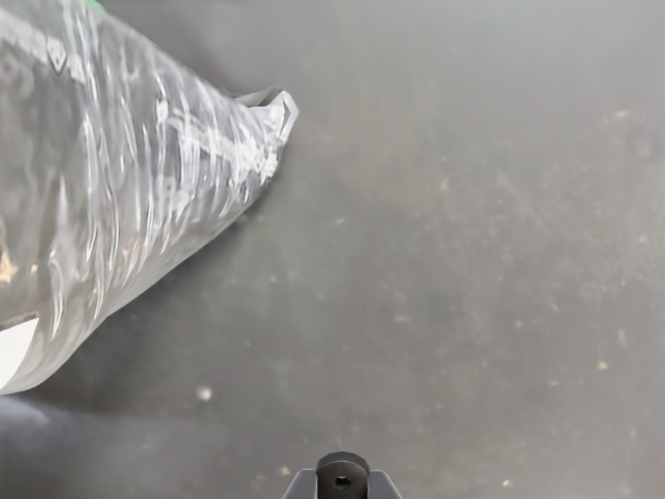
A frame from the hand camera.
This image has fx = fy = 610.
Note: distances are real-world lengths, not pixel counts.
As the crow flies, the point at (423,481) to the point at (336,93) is 23.5 centimeters.
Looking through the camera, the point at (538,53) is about 34.1 centimeters away.
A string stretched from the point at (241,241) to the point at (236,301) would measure 3.6 centimeters.
